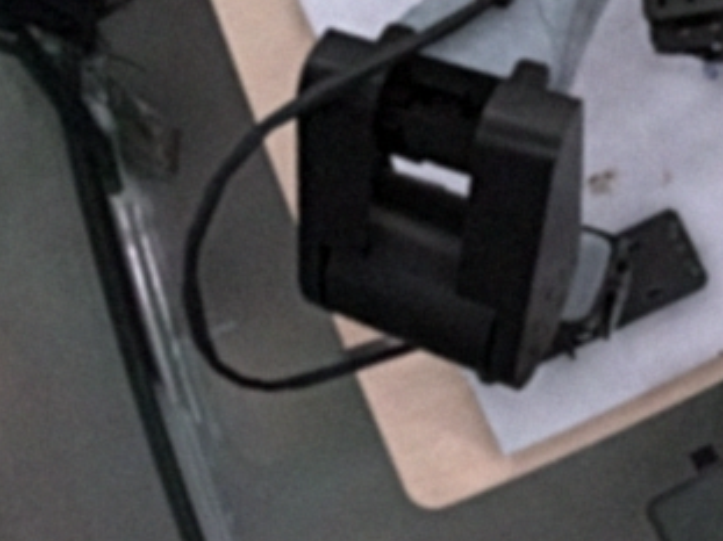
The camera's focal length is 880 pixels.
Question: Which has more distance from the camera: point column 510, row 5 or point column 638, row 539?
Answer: Point column 638, row 539, I'd say.

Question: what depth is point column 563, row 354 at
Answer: About 0.676 meters.

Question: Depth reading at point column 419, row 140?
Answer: The camera is 0.301 meters from point column 419, row 140.

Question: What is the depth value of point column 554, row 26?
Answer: That's 0.273 meters.

